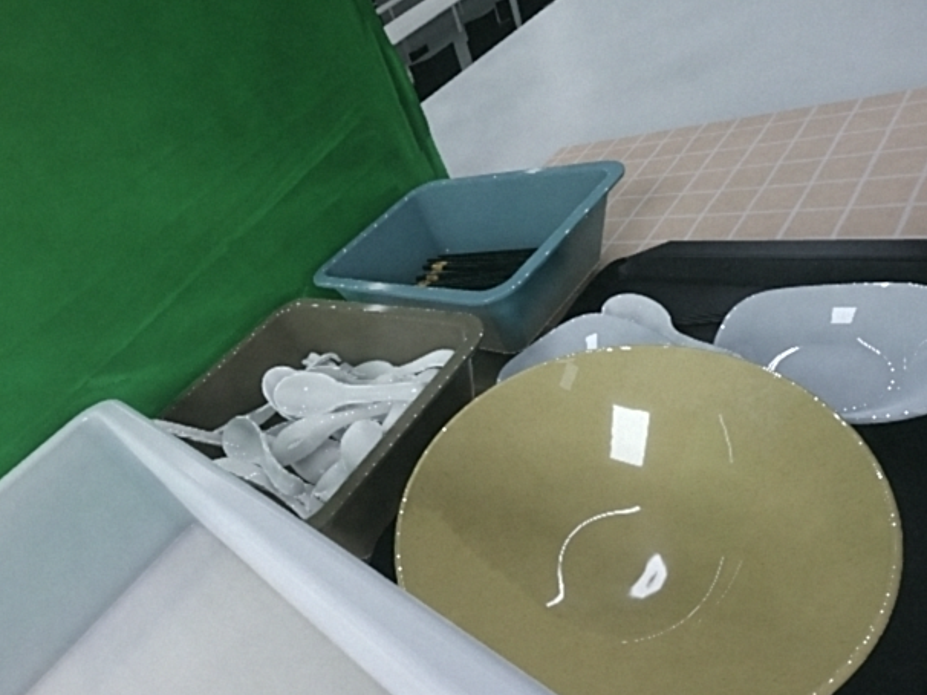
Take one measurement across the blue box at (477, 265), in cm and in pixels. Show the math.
Actual size ~ 30.6 cm
Opposite edges: (316, 285), (601, 251)
Size in the image = sqrt((601 - 316)**2 + (285 - 251)**2) = 287 px
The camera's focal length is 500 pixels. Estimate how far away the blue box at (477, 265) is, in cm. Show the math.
Distance from the camera = focal length * actual size / size in the image = 500 * 30.6 / 287 = 53.3 cm
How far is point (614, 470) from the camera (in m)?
0.318
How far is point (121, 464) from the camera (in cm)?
45.4
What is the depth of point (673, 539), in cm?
28.4
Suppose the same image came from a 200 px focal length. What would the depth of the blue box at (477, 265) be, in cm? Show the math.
Distance from the camera = focal length * actual size / size in the image = 200 * 30.6 / 287 = 21.3 cm
